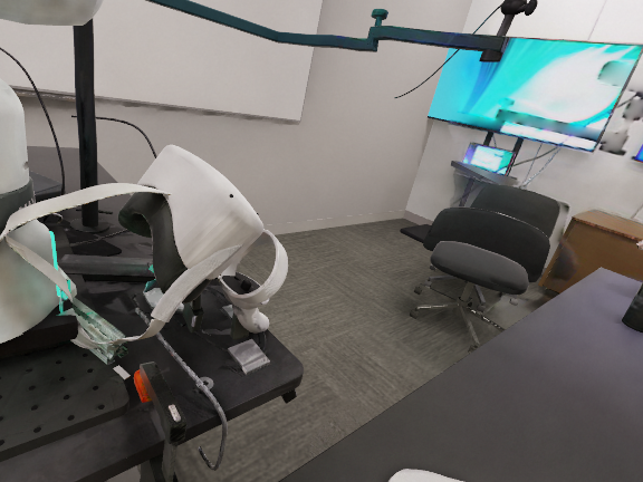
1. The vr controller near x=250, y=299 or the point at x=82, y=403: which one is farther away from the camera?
the vr controller near x=250, y=299
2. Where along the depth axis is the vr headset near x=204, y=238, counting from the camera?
roughly 34.4 centimeters
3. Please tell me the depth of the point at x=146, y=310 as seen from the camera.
roughly 50.3 centimeters
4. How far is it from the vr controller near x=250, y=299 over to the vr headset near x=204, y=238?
roughly 11.1 centimeters
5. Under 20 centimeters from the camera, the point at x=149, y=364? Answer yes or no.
no
